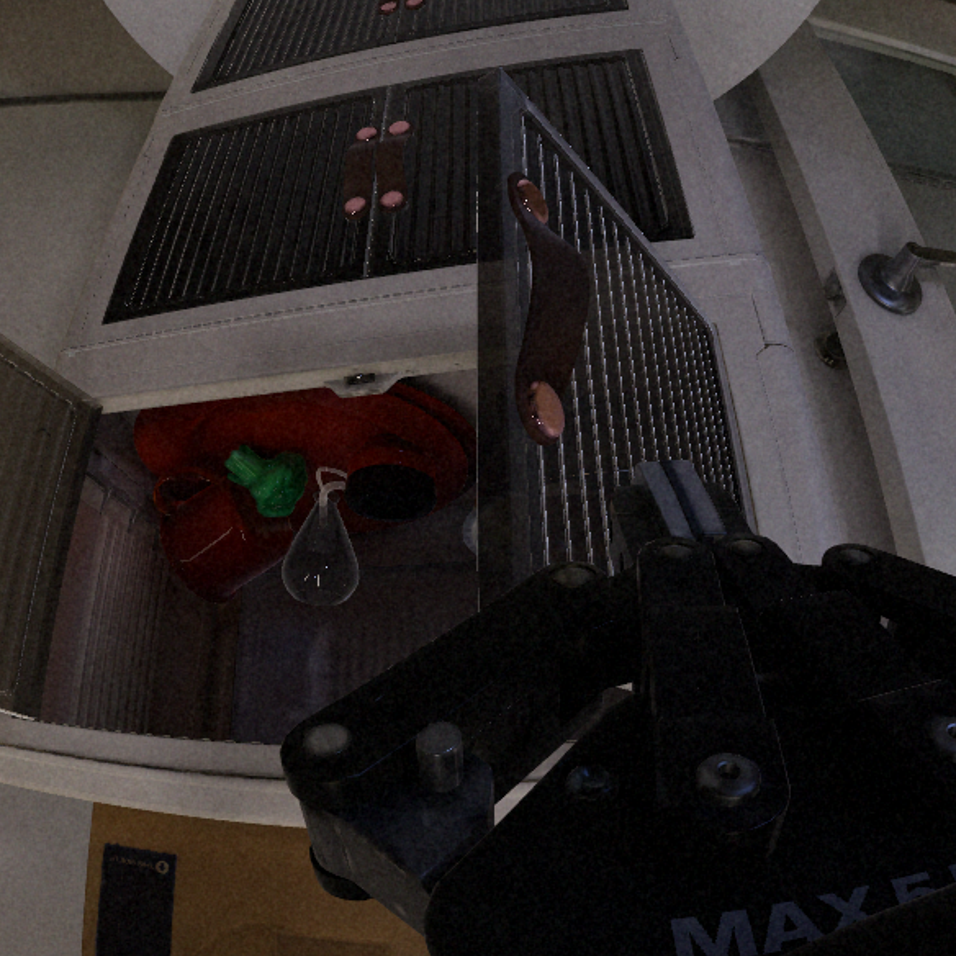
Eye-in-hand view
Seen from the wrist camera, the point at [288, 302] is offset from the fingertips by 15.7cm left.
In the pointing direction, the distance still to close between the jaws and the green toy broccoli at [282, 482] is 34.0cm.
To line up with the green toy broccoli at [282, 482], the gripper must shift left.
From the hand's current position, the red mug at [228, 521] is to the left.
The sideways and vertical offset from the gripper's axis to the point at [149, 866] is 22.2cm left and 26.5cm down.
To touch the point at [395, 942], the robot must shift its gripper 8.4cm left, 25.7cm down and 5.0cm forward.
In the tool frame, the up-or-down offset from the tool line to the red mug at [228, 521] is 17.1cm down.
